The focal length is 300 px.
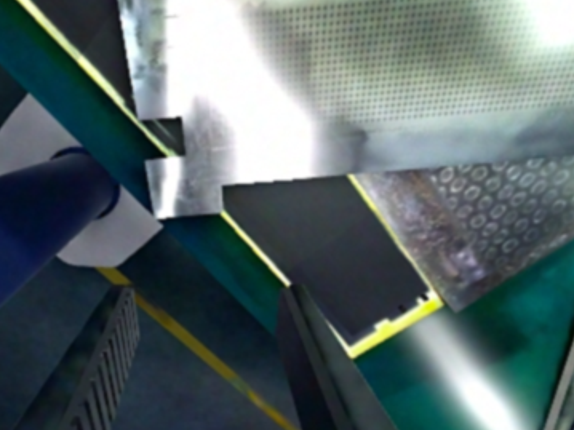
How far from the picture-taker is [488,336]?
0.242 metres

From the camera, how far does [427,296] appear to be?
213 mm

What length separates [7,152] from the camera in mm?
670

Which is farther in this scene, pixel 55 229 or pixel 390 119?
pixel 55 229

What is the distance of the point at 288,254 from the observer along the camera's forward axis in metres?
0.179

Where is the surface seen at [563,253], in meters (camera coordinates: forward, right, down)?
(0.230, 0.152, 0.027)

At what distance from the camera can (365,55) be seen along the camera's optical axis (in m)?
0.154

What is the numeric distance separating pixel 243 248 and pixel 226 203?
0.031 metres

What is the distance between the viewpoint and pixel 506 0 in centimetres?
16.4

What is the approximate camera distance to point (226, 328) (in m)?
1.067

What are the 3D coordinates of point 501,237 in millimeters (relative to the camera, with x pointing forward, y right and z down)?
(212, 112, 16)

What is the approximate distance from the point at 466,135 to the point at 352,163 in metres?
0.054

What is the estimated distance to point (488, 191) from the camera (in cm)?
19.9

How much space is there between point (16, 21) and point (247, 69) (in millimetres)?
104

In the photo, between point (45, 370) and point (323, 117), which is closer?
point (323, 117)

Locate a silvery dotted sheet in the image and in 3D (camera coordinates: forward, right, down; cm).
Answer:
[515, 215], at (20.9, 11.5, 0.4)

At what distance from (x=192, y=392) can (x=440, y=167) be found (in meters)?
1.313

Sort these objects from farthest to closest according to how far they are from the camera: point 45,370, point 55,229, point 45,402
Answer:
1. point 45,370
2. point 55,229
3. point 45,402
